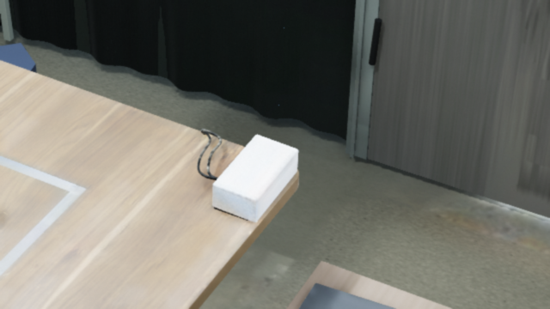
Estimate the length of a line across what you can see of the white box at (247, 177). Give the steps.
Actual span ≈ 13.8 cm
Edges: (197, 171), (288, 182)
Span in the image = √((288 - 197)² + (182 - 171)²) = 92 px
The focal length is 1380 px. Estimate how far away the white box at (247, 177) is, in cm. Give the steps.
Distance from the camera = focal length × actual span / span in the image = 1380 × 13.8 / 92 = 207.0 cm
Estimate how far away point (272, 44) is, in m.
3.51
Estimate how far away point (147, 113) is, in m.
2.23
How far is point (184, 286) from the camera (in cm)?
191.0
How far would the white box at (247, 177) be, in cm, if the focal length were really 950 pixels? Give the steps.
Distance from the camera = focal length × actual span / span in the image = 950 × 13.8 / 92 = 142.5 cm
